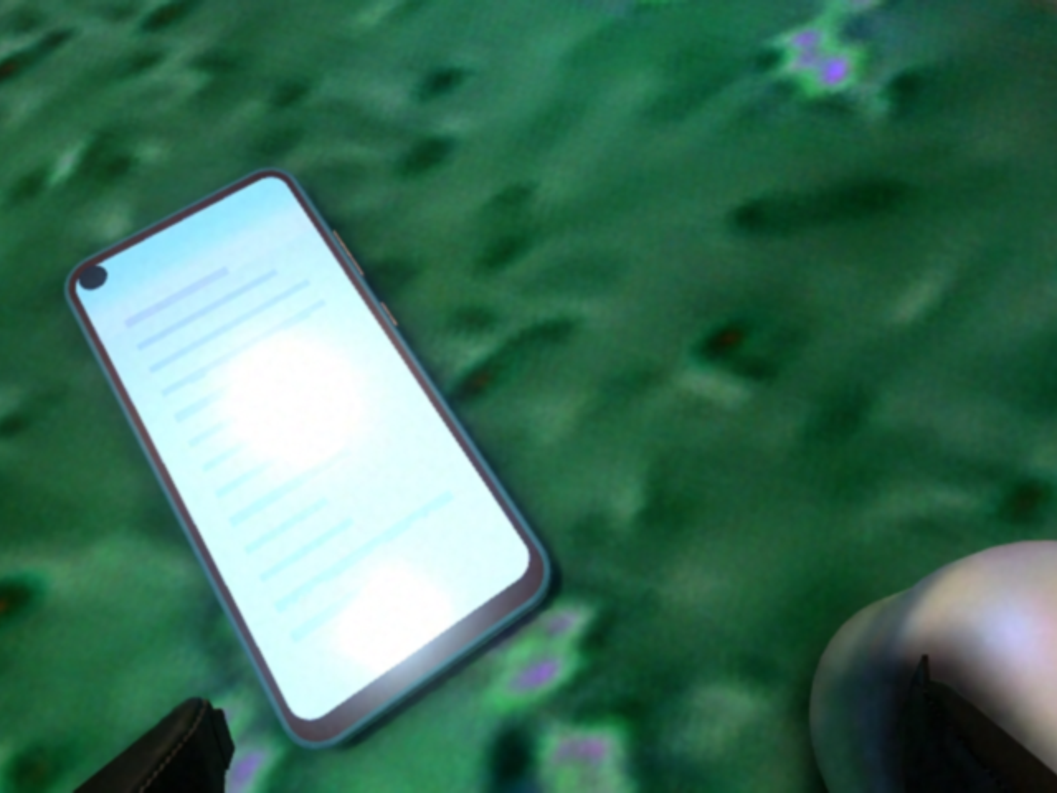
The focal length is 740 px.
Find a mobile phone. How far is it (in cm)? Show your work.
Location: (296, 531)
Endpoints: (177, 520), (435, 385)
Size in pixels = √((435 - 177)² + (520 - 385)²) = 291 px
True size ≈ 7.7 cm
Depth = focal length × true size / size in pixels = 740 × 7.7 / 291 = 19.6 cm
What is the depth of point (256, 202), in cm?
23.4
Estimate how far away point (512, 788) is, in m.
0.18
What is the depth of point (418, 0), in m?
0.28
